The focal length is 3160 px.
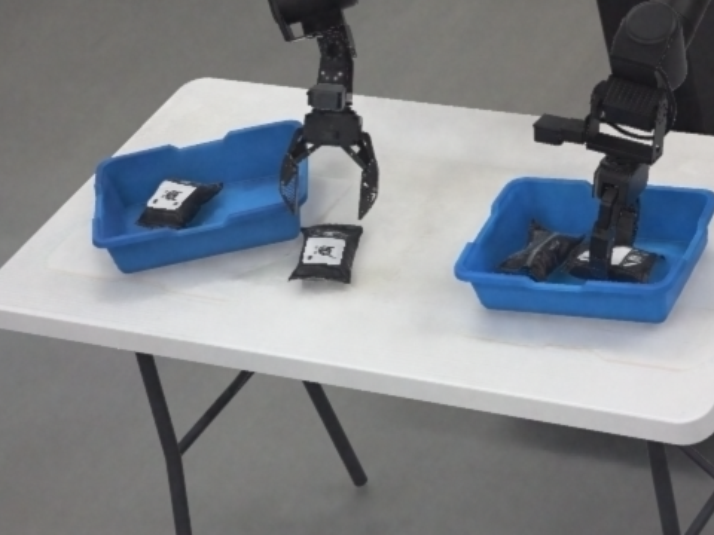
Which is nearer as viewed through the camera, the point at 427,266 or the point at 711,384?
the point at 711,384

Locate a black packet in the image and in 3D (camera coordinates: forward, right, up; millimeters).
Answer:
(325, 263), at (4490, -45, 5)

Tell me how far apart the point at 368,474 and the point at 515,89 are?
3.987ft

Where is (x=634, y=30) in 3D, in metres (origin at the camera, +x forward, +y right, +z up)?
(4.205, 0.370, 0.316)

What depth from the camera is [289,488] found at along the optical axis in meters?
5.38

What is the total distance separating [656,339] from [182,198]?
2.721 feet

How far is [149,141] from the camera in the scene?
4.94 metres

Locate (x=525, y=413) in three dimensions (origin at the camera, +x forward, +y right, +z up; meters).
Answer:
(4.193, 0.224, -0.195)

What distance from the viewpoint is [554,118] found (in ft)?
14.13

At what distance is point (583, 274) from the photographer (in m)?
4.34

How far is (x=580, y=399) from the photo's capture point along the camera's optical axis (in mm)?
4146

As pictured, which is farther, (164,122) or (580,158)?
(164,122)

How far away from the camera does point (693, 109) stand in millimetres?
5094

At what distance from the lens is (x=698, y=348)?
4.18 m

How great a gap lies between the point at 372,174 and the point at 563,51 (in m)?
1.98

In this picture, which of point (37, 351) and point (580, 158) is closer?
point (580, 158)

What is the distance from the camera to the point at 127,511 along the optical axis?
5.43 metres

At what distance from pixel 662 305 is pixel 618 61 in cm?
33.1
